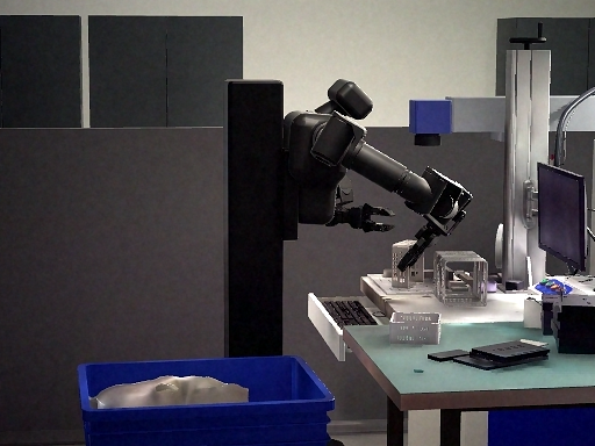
Input: Guess how far the small white box at (533, 317) is from the lens. I need it in centimetres. Roughly is fine. Just the number.
Output: 380
Input: Guess how far the black computer monitor at (554, 182) is from the lens. I need it in centimetres. Roughly is fine. Just the number.
Output: 412
Input: Guess how far the dark box at (582, 309) is from the lens. I need it in centimetres. Roughly is fine. Just the number.
Output: 343
Input: Guess how far the spot at (327, 308) is from the lens. I need it in centimetres. Roughly is fine. Just the number.
Output: 439
Input: Guess how far the spot at (296, 138) is from the lens. I need it in centimetres. Roughly is fine. Just the number.
Output: 400
Input: Guess how far the spot at (561, 303) is from the lens. I need it in centimetres. Roughly is fine. Just the number.
Output: 346
Input: At what distance from the camera does the spot at (546, 65) appear (centimetres)? Roughly is fine. Just the number.
Output: 431
Input: is the spot at (159, 434) nearer to camera compared to the spot at (361, 159)
Output: Yep.
